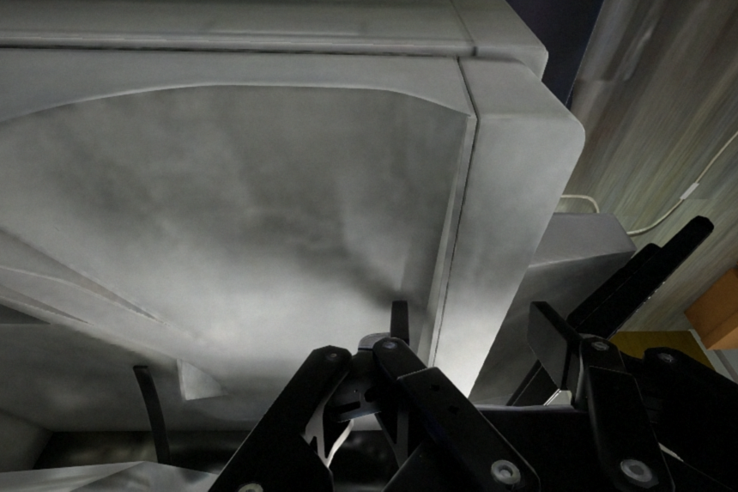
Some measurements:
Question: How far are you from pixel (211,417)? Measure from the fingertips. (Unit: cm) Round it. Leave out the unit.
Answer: 28

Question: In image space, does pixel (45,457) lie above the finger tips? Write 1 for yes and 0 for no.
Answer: 0

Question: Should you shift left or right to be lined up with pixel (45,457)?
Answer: left

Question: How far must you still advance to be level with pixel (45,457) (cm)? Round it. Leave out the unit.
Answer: 11

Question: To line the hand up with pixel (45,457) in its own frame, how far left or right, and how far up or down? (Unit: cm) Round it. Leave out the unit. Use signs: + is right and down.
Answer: (-36, 20)

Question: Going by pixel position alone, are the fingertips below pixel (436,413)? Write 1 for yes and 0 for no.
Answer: 0

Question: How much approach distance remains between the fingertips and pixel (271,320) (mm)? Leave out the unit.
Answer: 5

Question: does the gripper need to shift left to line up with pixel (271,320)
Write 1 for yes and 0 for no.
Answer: 1

